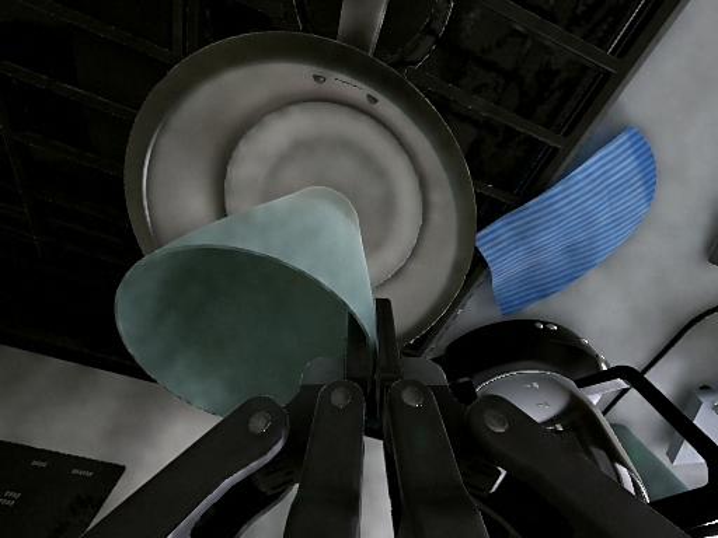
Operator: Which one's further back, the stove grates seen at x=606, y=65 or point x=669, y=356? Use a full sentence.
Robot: Checking the stove grates seen at x=606, y=65 against point x=669, y=356, the farther from the camera turns out to be point x=669, y=356.
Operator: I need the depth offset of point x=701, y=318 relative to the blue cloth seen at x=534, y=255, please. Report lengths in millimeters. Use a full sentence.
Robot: Relative to the camera, point x=701, y=318 is deeper than the blue cloth seen at x=534, y=255 by 55 millimeters.
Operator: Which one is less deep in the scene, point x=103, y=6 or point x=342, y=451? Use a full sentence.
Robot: Of point x=103, y=6 and point x=342, y=451, the camera is closer to point x=342, y=451.
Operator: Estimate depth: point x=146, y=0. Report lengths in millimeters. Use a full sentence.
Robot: Looking through the camera, point x=146, y=0 is about 199 millimeters away.
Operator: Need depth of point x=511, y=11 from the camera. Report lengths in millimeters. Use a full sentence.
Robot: The scene depth at point x=511, y=11 is 168 millimeters.
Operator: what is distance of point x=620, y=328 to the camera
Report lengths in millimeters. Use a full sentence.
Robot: Point x=620, y=328 sits 334 millimeters from the camera.
